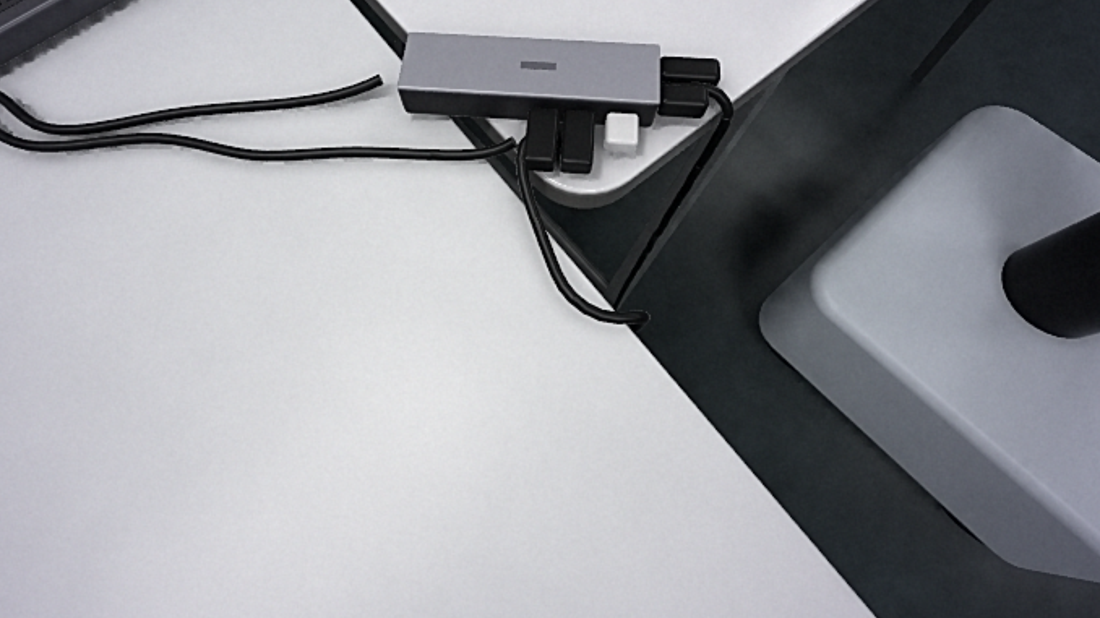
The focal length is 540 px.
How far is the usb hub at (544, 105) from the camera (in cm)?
24.2
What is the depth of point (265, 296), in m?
0.230
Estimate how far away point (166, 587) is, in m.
0.191
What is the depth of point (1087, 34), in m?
1.195
